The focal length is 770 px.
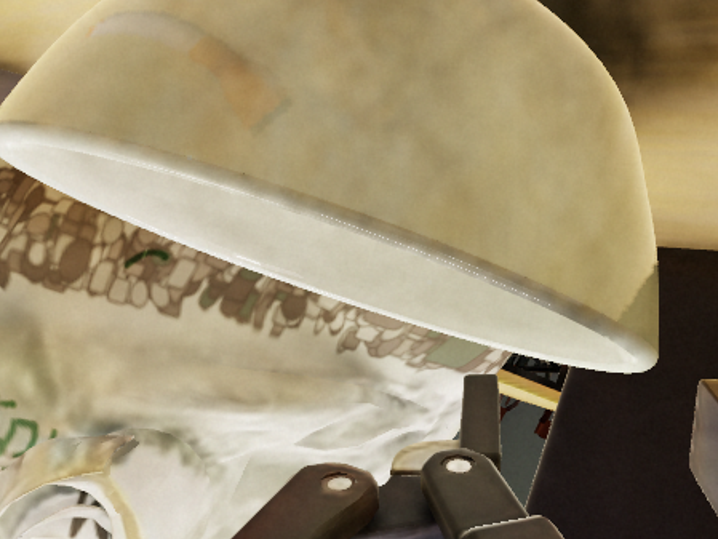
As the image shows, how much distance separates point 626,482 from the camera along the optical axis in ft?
0.849

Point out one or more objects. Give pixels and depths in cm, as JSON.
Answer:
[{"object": "bowl", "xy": [261, 85], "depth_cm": 10.1}]

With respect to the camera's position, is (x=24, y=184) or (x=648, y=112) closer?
(x=648, y=112)

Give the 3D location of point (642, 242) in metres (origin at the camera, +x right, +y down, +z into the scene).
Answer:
(0.046, -0.004, 0.121)

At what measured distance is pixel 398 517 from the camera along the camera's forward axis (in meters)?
0.117

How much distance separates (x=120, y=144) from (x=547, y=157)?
0.184ft

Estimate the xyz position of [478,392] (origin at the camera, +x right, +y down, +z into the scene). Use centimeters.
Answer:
(2.4, 2.5, 15.3)

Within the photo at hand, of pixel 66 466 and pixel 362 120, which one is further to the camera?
pixel 66 466

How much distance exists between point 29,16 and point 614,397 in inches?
9.56

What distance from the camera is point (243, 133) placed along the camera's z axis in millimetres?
98

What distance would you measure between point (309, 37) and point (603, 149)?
47 millimetres

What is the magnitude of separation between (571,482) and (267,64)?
222mm

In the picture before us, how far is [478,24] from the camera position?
0.111m

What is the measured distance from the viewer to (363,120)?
99mm

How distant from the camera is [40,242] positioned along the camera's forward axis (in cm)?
31.7

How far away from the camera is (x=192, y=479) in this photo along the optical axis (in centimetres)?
30.5

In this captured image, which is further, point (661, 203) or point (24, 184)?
point (24, 184)

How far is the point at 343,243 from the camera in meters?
0.218
